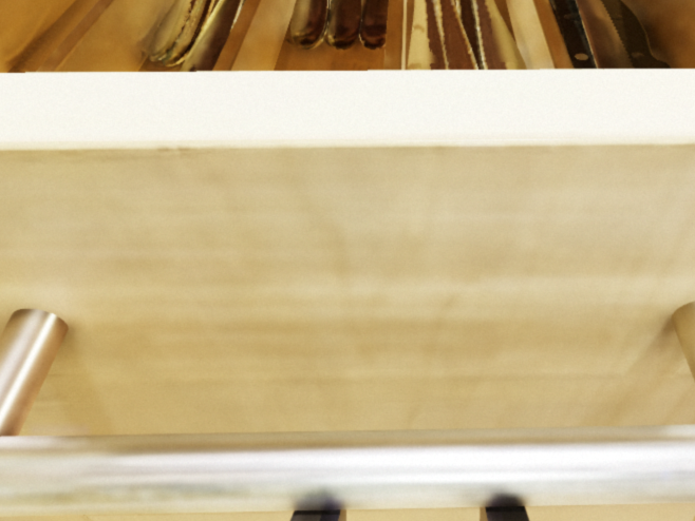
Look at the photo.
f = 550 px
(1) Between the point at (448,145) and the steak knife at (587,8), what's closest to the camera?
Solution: the point at (448,145)
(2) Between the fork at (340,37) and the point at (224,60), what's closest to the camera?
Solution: the point at (224,60)
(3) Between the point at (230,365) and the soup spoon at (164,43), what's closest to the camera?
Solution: the point at (230,365)
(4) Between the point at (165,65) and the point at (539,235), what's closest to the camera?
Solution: the point at (539,235)
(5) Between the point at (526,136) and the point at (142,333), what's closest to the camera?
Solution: the point at (526,136)
